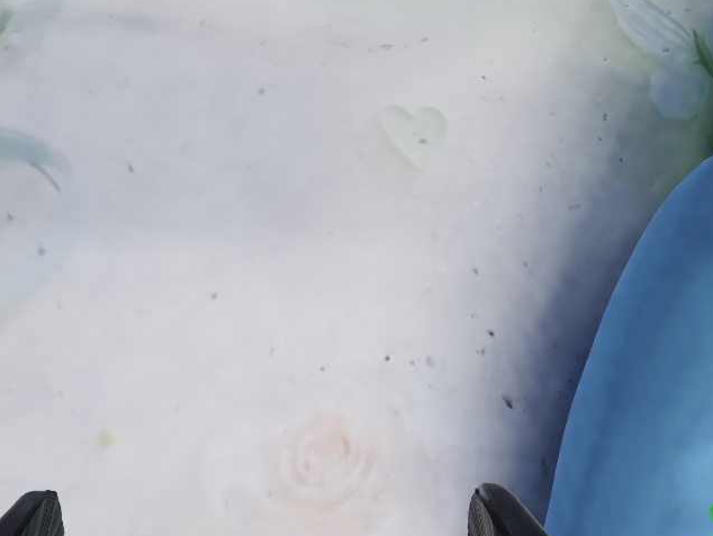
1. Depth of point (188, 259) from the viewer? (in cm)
27.2 centimetres.
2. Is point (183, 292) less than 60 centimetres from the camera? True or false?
True.
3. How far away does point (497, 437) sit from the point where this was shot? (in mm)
297 millimetres.
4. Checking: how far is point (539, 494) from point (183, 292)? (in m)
0.175 metres.
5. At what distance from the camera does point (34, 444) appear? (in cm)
24.0 centimetres.
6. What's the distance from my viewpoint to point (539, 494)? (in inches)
11.7 inches.
